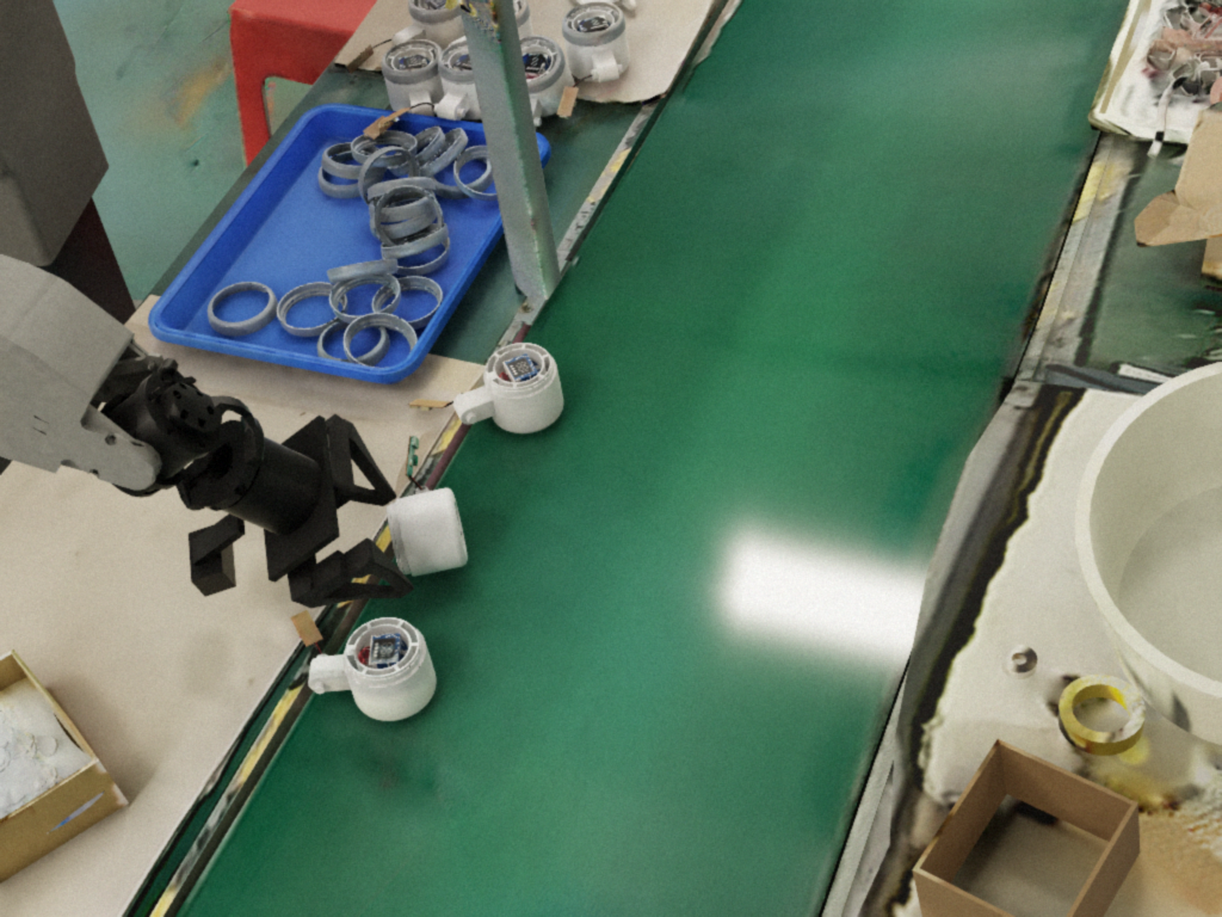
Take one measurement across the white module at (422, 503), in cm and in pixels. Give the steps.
Actual span ≈ 5.0 cm
Edge pixels: (386, 511), (454, 497)
Span in pixels = √((454 − 386)² + (511 − 497)²) = 69 px
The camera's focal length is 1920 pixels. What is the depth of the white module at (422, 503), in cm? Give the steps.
Depth = focal length × actual span ÷ span in pixels = 1920 × 5.0 ÷ 69 = 139.1 cm
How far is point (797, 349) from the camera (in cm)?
153.9
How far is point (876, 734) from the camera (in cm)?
127.4
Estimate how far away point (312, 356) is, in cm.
154.9
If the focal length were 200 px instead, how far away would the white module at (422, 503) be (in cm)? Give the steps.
Depth = focal length × actual span ÷ span in pixels = 200 × 5.0 ÷ 69 = 14.5 cm
